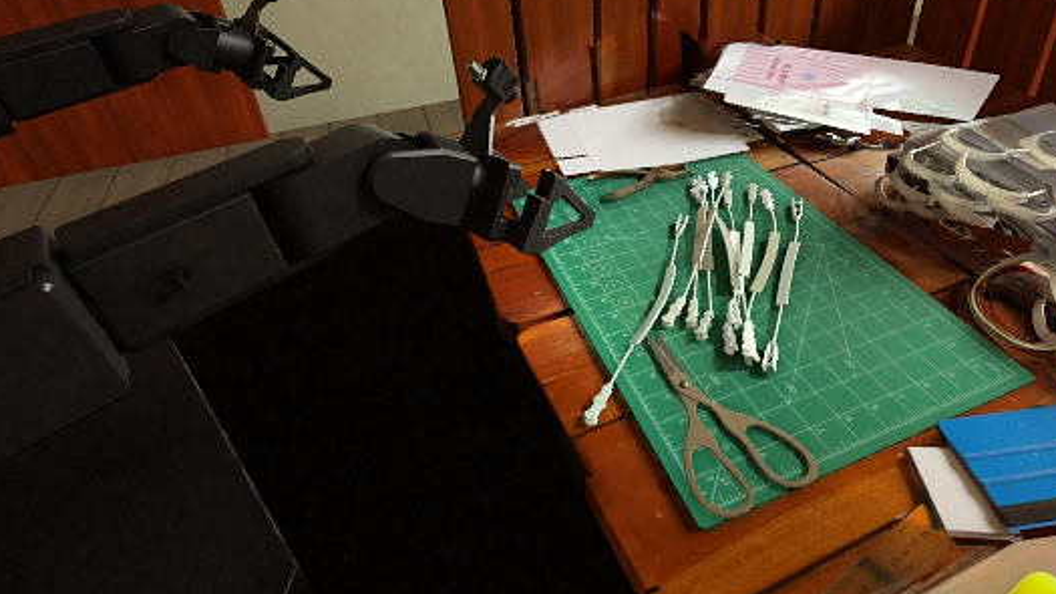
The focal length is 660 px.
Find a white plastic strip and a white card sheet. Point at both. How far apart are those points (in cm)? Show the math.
White plastic strip: pixel (654, 311), depth ≈ 58.2 cm
White card sheet: pixel (709, 133), depth ≈ 87.0 cm
Offset in the image plane ≈ 22.0 cm
Depth offset = 87.0 - 58.2 = 28.8 cm
Total distance = √(offset in the image plane² + depth offset²) = √(22.0² + 28.8²) = 36.2 cm
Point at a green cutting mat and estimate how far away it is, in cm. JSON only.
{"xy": [869, 373], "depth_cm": 52.4}
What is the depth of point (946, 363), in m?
0.53
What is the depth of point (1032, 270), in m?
0.58
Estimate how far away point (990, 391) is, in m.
0.50
